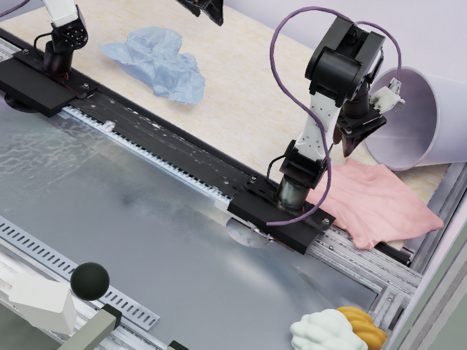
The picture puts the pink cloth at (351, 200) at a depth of 1.62 m.
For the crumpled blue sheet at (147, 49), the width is 0.24 m.
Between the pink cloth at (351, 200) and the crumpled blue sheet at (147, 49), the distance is 0.61 m.
